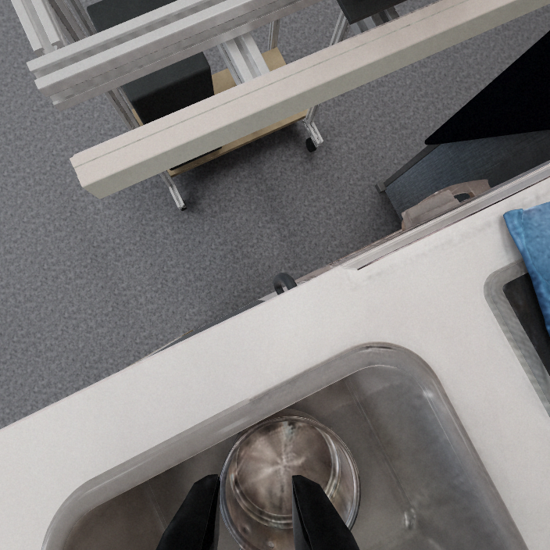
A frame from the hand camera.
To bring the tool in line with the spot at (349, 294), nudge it right.
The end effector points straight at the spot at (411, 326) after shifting 9.4 cm to the right and 7.6 cm up.
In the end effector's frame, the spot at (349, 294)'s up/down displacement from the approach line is 9.5 cm up.
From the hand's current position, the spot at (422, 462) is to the right.
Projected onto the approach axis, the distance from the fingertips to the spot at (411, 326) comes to 3.1 cm.
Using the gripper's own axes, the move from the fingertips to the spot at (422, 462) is 11.3 cm to the right, 1.8 cm down and 5.5 cm forward.
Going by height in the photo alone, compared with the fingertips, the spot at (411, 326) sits higher.
